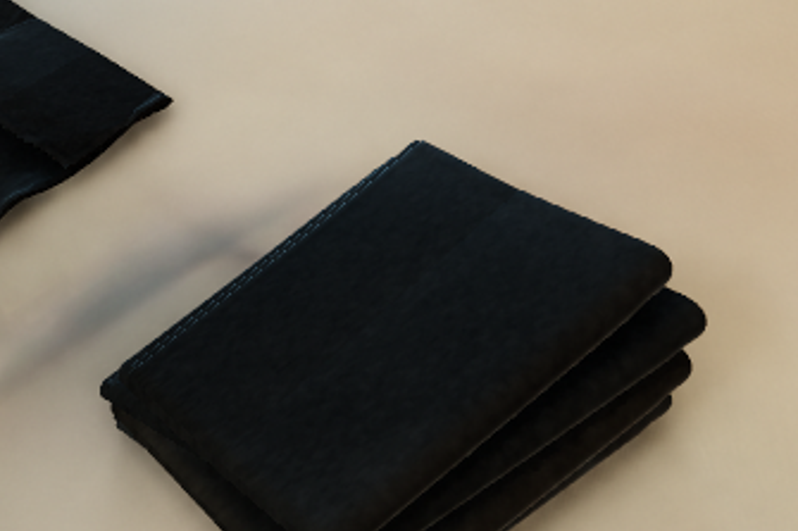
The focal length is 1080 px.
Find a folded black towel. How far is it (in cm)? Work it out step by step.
Pixel: (287, 353)
Opposite edges: (219, 472), (546, 200)
Size in pixels = sqrt((546 - 219)**2 + (472 - 200)**2) = 425 px
Physical size ~ 17.0 cm
Distance = focal length * physical size / size in pixels = 1080 * 17.0 / 425 = 43.2 cm
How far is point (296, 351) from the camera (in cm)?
42.9
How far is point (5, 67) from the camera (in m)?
0.668
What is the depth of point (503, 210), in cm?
44.7
